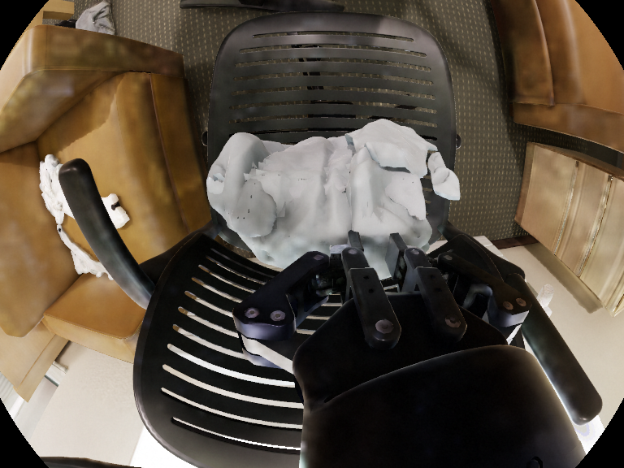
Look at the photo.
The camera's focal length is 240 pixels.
At what distance from the camera does the surface at (101,289) appear? Tell me briefly.
It's 53.2 centimeters away.
Which one is closer up, the black chair seen at (140,283) or the crumpled pale grey cloth seen at (305,192)? Tell me briefly.
Pretty sure it's the crumpled pale grey cloth.
Estimate the real-world distance between the crumpled pale grey cloth seen at (305,192) and the black chair seen at (140,283). Tell me briefly.
Estimated: 24.4 centimeters.
Could you figure out which of the surface at (445,132) and the surface at (509,128) is farther away? Tell me briefly.
The surface at (509,128) is the more distant one.
What's the range from the camera to the surface at (452,264)? Tell me briefly.
About 11.1 centimeters.
Checking: how far is the surface at (288,397) from my camera right now? Tell me briefly.
Roughly 24.0 centimeters from the viewpoint.
Can you see whether the surface at (232,444) or the surface at (270,6) is farther from the camera? Tell me briefly.
The surface at (270,6) is further away.
